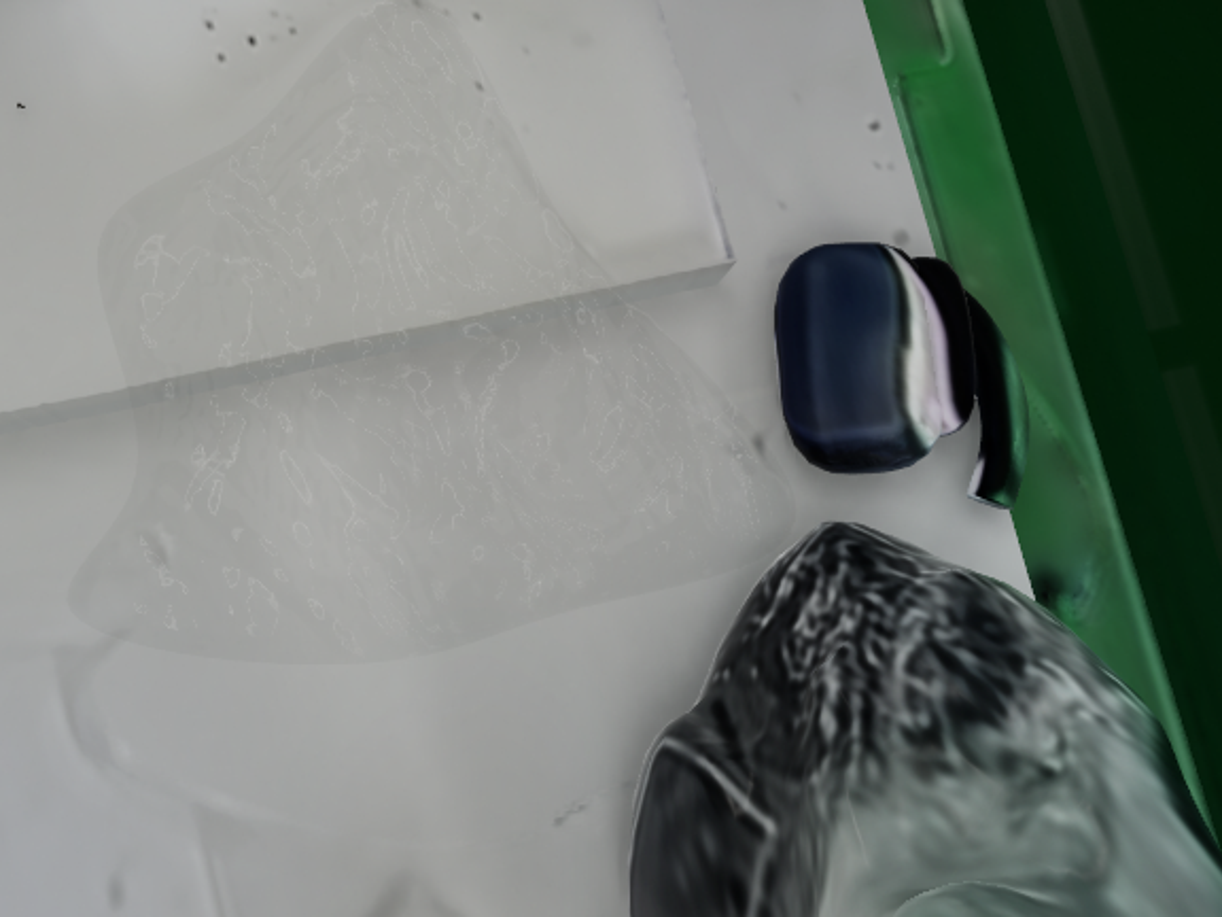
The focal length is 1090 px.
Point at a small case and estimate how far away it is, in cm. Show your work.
Position in the image: (904, 355)
Edge pixels: (774, 340), (1026, 394)
Span in the image = √((1026 − 774)² + (394 − 340)²) = 258 px
Actual span ≈ 7.4 cm
Distance from the camera = focal length × actual span / span in the image = 1090 × 7.4 / 258 = 31.3 cm
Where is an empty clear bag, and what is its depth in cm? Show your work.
Position in the image: (357, 391)
Edge pixels: (99, 630), (594, 261)
Span in the image = √((594 − 99)² + (630 − 261)²) = 617 px
Actual span ≈ 15.6 cm
Distance from the camera = focal length × actual span / span in the image = 1090 × 15.6 / 617 = 27.6 cm
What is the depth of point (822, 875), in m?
0.222
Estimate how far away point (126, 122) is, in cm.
28.1
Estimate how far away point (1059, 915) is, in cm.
20.3
